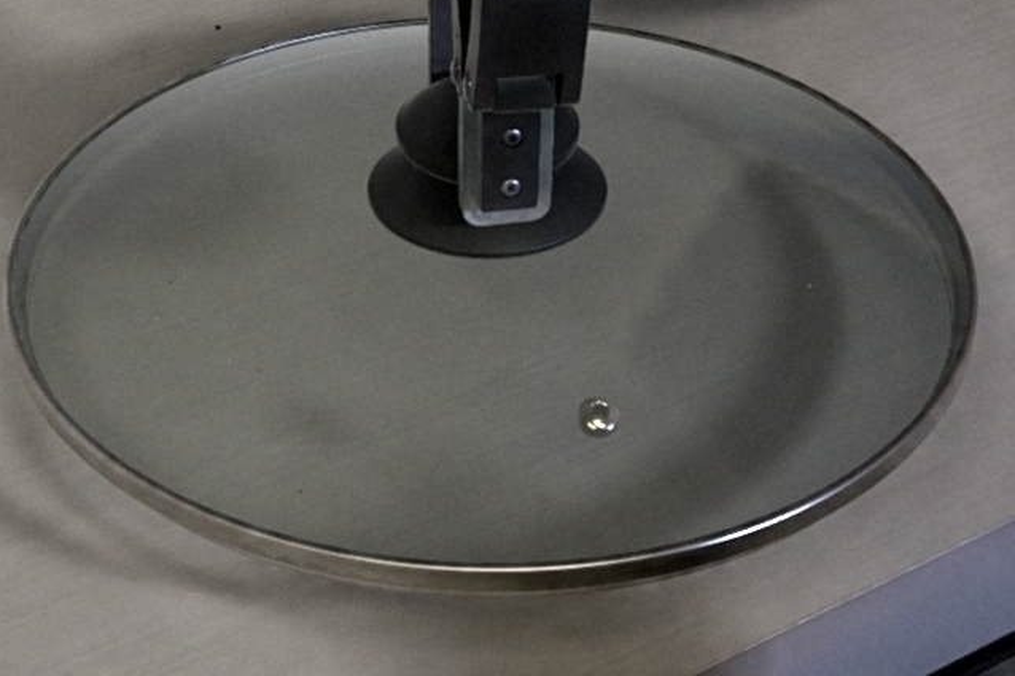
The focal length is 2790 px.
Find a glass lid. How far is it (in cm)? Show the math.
Location: (276, 338)
Endpoints: (3, 295), (976, 323)
Apparent size = √((976 - 3)² + (323 - 295)²) = 973 px
Physical size ≈ 24.2 cm
Distance from the camera = focal length × physical size / apparent size = 2790 × 24.2 / 973 = 69.4 cm
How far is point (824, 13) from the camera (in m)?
0.874
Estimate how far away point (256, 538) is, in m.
0.620
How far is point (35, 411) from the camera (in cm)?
70.3
